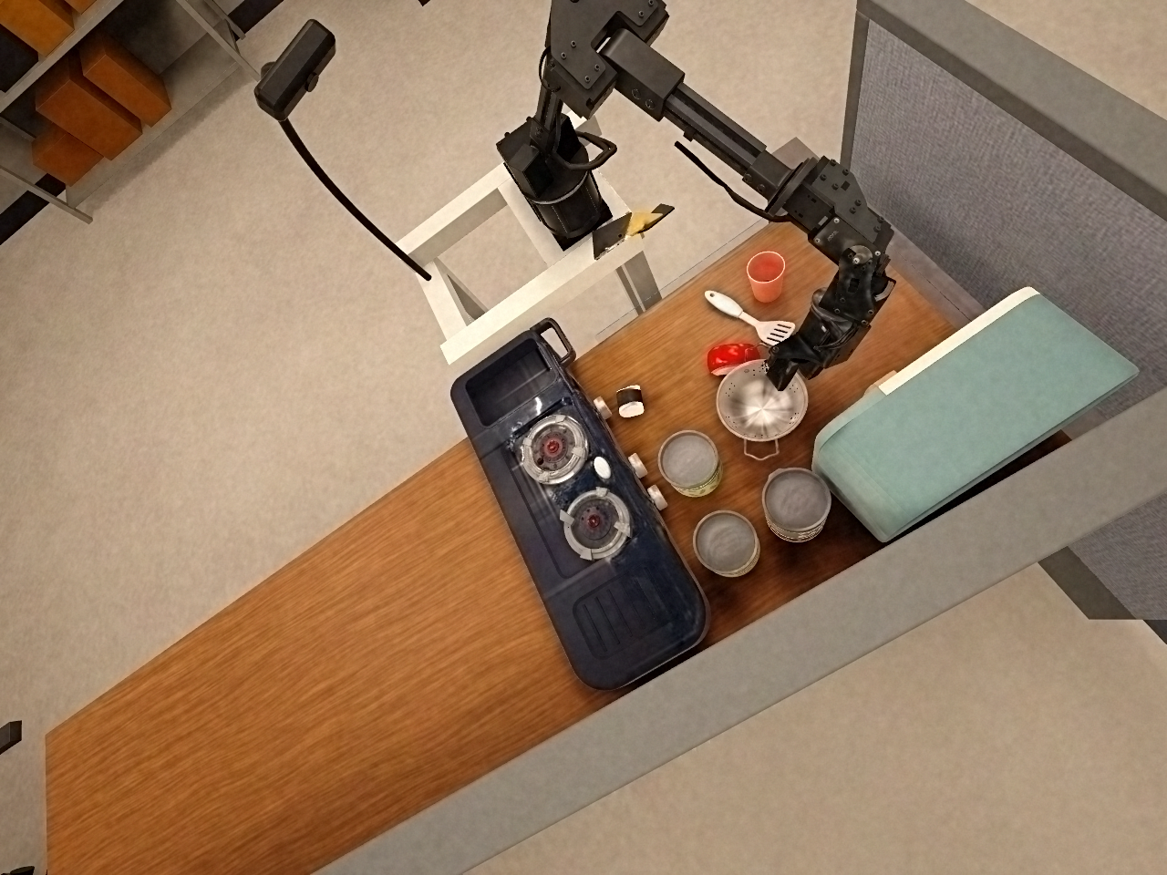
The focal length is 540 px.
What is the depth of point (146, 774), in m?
0.781
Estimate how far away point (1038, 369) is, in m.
0.416
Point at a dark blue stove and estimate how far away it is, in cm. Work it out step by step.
Pixel: (548, 446)
Edges: (509, 341), (656, 668)
Span in the image = √((656 - 509)² + (668 - 341)²) = 359 px
Real span ≈ 44.4 cm
Depth = focal length × real span / span in the image = 540 × 44.4 / 359 = 66.8 cm
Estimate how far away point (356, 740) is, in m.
0.684
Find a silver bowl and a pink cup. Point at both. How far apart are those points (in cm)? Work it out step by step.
Silver bowl: pixel (773, 411), depth ≈ 62.0 cm
Pink cup: pixel (761, 271), depth ≈ 66.5 cm
Offset across the image ≈ 17.4 cm
Depth offset = 66.5 - 62.0 = 4.5 cm
Distance = √(offset across the image² + depth offset²) = √(17.4² + 4.5²) = 18.0 cm
